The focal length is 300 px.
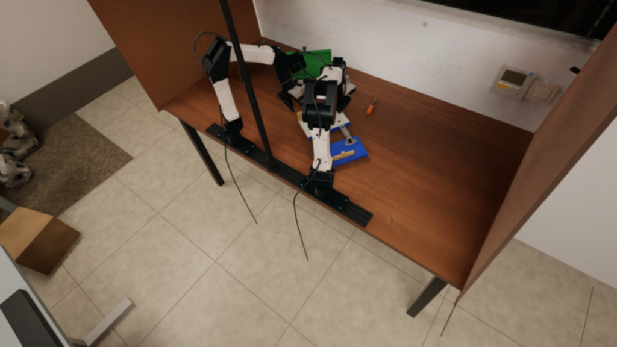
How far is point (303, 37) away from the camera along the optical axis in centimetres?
171.7

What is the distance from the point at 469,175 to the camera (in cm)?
117.1

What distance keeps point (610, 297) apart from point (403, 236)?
1397 mm

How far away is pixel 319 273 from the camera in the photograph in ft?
5.712

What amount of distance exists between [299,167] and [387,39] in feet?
2.433

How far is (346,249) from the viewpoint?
1812mm

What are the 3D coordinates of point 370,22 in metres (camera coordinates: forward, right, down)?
(1.391, 0.292, -0.708)

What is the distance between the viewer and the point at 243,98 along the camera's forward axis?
157.2 centimetres

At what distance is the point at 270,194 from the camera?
210.0 centimetres

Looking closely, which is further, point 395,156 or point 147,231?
point 147,231

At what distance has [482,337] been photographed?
1.483 m

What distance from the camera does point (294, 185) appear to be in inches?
47.67

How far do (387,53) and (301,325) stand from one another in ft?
4.809

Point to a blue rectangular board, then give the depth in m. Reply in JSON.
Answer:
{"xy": [356, 151], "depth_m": 1.263}

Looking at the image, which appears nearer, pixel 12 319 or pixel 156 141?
pixel 12 319

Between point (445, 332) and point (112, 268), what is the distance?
6.487 feet

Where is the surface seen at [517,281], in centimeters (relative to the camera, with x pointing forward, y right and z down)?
(162.4, 114.3, 59.2)
